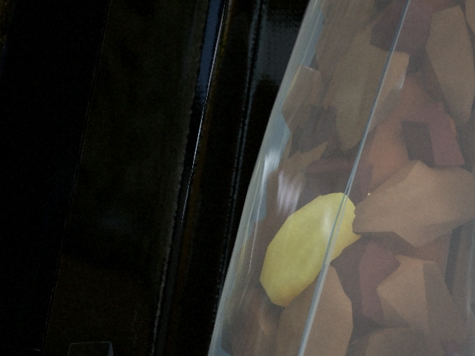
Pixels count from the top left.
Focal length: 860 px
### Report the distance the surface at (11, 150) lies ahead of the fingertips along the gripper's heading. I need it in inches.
Estimated 2.4 inches.

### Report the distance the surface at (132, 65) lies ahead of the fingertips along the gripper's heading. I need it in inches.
Estimated 2.0 inches.

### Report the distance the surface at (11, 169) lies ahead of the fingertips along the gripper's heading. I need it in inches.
Estimated 2.3 inches.

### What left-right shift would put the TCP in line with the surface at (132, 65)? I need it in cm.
4.1 centimetres to the left to line up with the surface at (132, 65).

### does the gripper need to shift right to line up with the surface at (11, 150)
nope

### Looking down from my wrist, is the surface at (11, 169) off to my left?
yep

